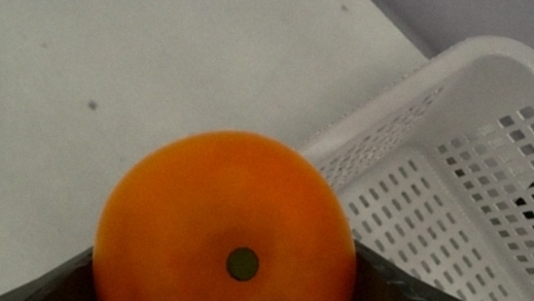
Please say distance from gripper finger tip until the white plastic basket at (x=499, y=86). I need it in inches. approximately 7.8 inches
